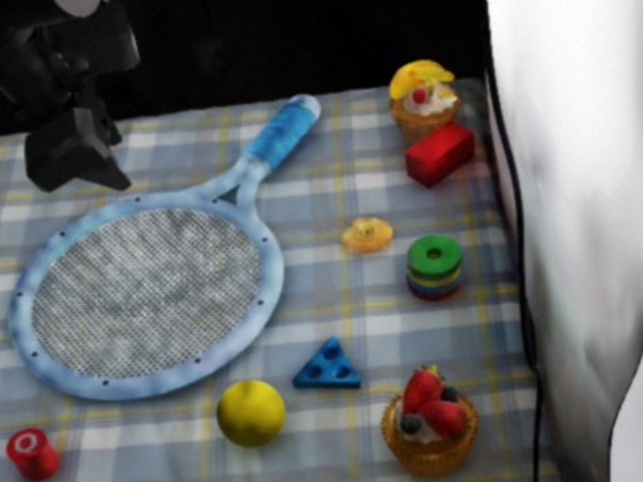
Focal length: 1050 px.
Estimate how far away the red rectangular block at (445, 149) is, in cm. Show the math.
Physical size: about 7.0 cm
Edge pixels: (408, 176), (471, 131)
Size in pixels = sqrt((471 - 408)^2 + (176 - 131)^2) = 77 px
Depth = focal length * physical size / size in pixels = 1050 * 7.0 / 77 = 95.5 cm
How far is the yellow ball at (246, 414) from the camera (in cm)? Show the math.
Physical size: about 4.9 cm
Edge pixels: (216, 414), (284, 414)
Size in pixels = 284 - 216 = 68 px
Depth = focal length * physical size / size in pixels = 1050 * 4.9 / 68 = 75.7 cm
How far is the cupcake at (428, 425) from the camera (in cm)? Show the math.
Physical size: about 6.9 cm
Edge pixels: (395, 394), (466, 459)
Size in pixels = sqrt((466 - 395)^2 + (459 - 394)^2) = 96 px
Depth = focal length * physical size / size in pixels = 1050 * 6.9 / 96 = 75.5 cm
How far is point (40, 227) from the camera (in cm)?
95.4
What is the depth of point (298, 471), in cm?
76.2
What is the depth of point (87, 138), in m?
0.77
